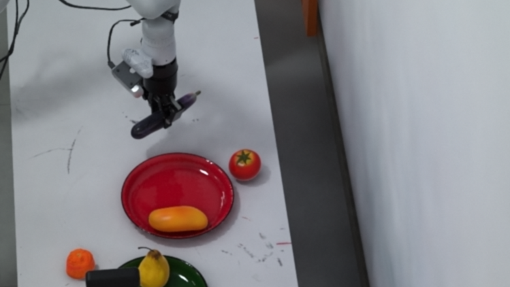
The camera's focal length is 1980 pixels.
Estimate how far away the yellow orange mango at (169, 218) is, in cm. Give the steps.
Actual span ≈ 12.6 cm
Edges: (148, 220), (206, 216)
Span in the image = √((206 - 148)² + (220 - 216)²) = 58 px
Depth = focal length · actual span / span in the image = 1980 · 12.6 / 58 = 430.1 cm
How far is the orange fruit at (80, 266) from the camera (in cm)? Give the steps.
Actual span ≈ 6.5 cm
Edges: (80, 248), (80, 278)
Span in the image = 278 - 248 = 30 px
Depth = focal length · actual span / span in the image = 1980 · 6.5 / 30 = 429.0 cm
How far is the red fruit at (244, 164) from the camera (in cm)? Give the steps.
Actual span ≈ 7.3 cm
Edges: (228, 164), (261, 164)
Span in the image = 261 - 228 = 33 px
Depth = focal length · actual span / span in the image = 1980 · 7.3 / 33 = 438.0 cm
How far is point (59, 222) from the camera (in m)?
4.356
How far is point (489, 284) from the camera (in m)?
3.399
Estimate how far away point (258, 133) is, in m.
4.554
